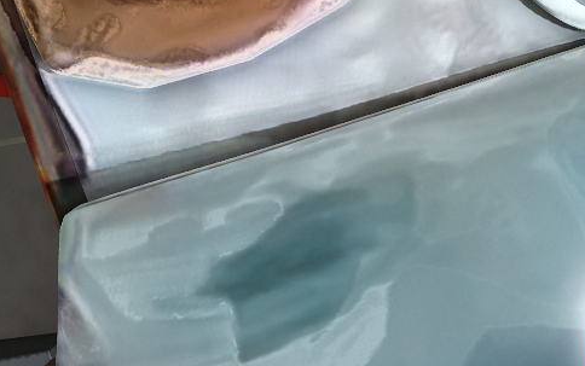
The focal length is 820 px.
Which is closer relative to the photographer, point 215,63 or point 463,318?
point 463,318

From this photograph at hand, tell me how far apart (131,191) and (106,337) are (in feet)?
0.153

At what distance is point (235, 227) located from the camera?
259mm

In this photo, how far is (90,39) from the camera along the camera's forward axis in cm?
28.0

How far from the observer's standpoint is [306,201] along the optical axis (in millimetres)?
262

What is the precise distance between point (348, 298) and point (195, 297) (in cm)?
4.8

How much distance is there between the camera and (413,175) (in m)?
0.264

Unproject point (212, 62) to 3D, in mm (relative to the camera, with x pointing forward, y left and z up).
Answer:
(279, 27, 41)

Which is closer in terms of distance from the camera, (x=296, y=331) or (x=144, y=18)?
(x=296, y=331)

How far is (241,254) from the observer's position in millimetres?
257

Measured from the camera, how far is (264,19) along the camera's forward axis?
27.8 cm

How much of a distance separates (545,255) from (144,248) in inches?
5.00

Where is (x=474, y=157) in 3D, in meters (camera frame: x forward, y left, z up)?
(0.264, -0.059, 0.008)

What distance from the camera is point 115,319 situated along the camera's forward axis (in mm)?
261

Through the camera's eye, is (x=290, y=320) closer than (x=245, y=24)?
Yes

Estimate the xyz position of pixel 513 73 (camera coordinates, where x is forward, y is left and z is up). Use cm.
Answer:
(26.8, -7.3, 3.6)

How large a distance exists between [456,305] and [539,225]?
0.122 feet

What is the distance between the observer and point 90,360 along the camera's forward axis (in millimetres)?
263

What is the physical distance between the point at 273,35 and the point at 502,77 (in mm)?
78

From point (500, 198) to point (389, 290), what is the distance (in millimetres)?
46

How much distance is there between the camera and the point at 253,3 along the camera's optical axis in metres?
0.278
